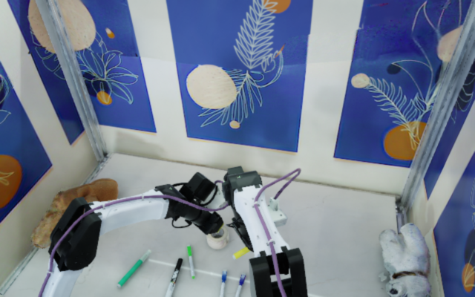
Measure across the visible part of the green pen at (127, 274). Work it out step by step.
Physical size ≈ 9.9 cm
Edge pixels: (118, 286), (141, 260)
Size in the image = sqrt((141 - 118)^2 + (286 - 260)^2) = 35 px
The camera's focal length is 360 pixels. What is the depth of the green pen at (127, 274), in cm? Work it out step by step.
Distance = focal length * physical size / size in the image = 360 * 9.9 / 35 = 101.8 cm
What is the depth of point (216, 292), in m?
1.048
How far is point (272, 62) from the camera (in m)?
1.104
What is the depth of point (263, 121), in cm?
125.3
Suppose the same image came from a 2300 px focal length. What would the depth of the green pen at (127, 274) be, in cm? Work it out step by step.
Distance = focal length * physical size / size in the image = 2300 * 9.9 / 35 = 650.6 cm
